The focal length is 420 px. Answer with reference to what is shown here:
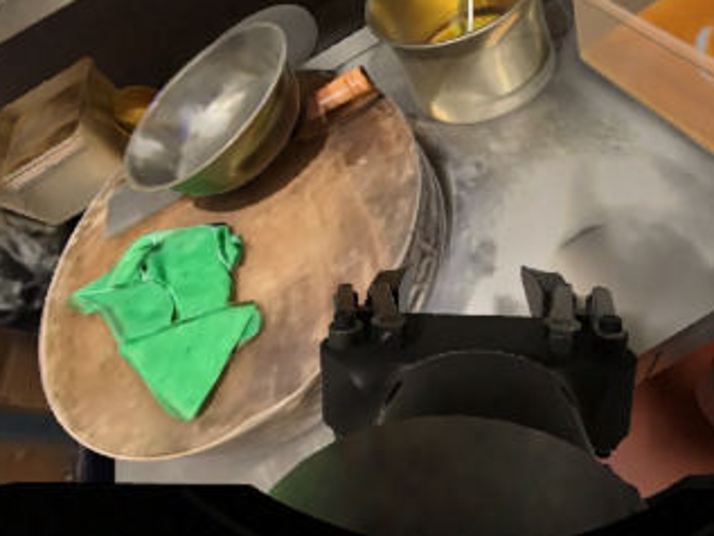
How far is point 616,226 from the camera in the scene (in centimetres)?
34.1

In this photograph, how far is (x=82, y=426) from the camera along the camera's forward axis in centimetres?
42.7

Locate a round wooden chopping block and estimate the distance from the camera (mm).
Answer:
(320,203), 406 mm

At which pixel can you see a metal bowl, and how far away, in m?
(199,109), 0.514 m

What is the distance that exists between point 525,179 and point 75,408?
1.514 feet

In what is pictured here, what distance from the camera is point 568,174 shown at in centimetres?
38.2

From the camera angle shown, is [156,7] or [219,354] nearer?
[219,354]

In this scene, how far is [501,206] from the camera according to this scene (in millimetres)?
407

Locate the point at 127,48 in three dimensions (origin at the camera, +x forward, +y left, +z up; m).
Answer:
(0.828, 0.385, 0.409)

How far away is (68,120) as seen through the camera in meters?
0.656

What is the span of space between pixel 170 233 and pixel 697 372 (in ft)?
3.605

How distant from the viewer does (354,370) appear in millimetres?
120

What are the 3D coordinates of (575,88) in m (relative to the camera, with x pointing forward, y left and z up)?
(0.416, -0.255, 0.207)

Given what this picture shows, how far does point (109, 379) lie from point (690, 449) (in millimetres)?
1071

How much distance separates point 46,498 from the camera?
0.017 metres

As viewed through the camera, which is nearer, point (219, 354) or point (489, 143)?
point (219, 354)

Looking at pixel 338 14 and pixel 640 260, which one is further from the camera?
pixel 338 14

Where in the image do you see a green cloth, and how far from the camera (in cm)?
(172, 316), 42.2 cm

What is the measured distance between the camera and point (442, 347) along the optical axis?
124 mm

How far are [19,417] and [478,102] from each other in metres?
0.777
